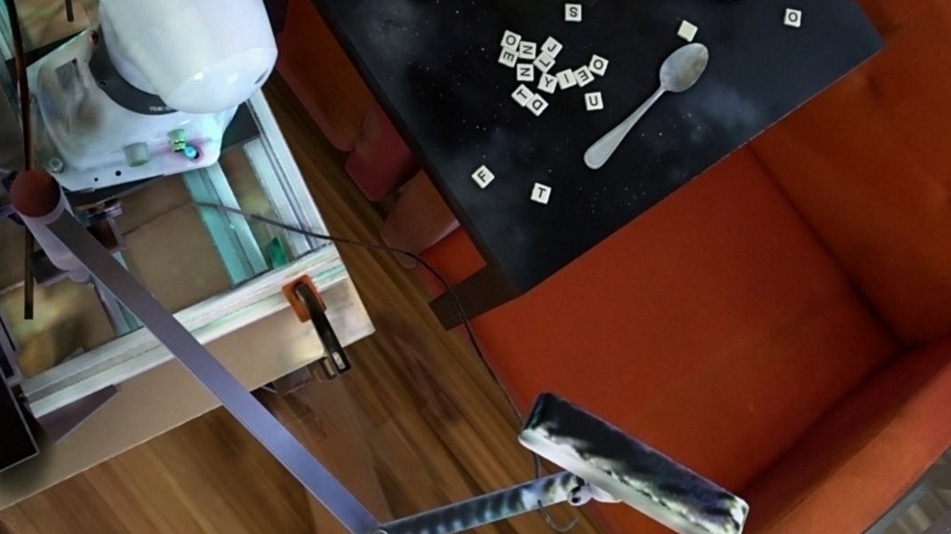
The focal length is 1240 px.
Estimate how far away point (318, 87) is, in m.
1.818
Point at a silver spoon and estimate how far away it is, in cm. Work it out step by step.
Pixel: (689, 67)
Opposite edges: (586, 164), (704, 46)
Apparent span = sqrt((704 - 586)**2 + (164 - 46)**2) = 167 px
Actual span ~ 19.7 cm
Depth = focal length * actual span / apparent span = 1240 * 19.7 / 167 = 146.3 cm
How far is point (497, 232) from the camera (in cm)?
135.7
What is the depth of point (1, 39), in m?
1.269
